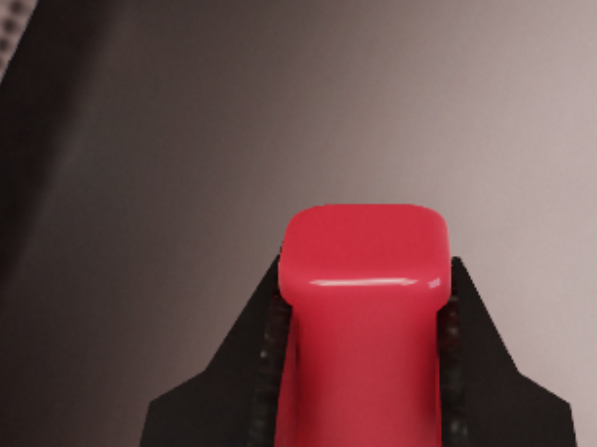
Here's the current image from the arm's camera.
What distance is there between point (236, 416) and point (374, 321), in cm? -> 2.2
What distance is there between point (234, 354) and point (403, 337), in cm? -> 2.0
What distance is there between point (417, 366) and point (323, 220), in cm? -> 2.2
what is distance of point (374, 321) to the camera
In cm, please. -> 13.1
